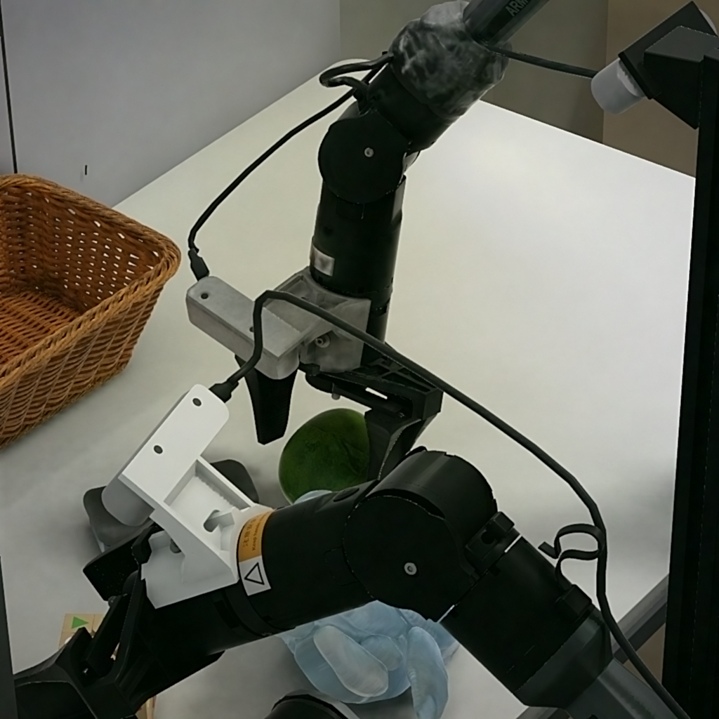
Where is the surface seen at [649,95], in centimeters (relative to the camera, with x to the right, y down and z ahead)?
(15.4, -14.0, 153.7)

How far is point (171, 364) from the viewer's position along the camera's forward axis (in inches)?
83.84

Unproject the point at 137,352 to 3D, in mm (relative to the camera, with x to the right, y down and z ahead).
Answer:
(-164, -5, 2142)

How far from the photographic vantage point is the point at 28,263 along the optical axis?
7.162 feet

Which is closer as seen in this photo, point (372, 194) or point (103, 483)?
point (372, 194)

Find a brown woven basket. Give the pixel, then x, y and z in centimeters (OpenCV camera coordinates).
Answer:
(64, 339), at (-20.3, -1.4, 200.0)

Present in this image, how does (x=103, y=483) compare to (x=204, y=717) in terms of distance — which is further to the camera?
(x=103, y=483)

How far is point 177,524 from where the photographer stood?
1383mm

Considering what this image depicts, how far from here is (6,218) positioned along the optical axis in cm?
217.5

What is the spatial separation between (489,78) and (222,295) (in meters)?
0.230

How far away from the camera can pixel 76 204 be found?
214.0 cm

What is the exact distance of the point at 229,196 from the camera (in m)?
2.318

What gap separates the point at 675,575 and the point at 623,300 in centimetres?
53.1

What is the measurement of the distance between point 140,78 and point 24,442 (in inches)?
14.59

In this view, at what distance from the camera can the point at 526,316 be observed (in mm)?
2174

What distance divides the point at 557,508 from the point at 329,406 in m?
0.198

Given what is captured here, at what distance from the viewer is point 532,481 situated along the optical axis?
2.009m
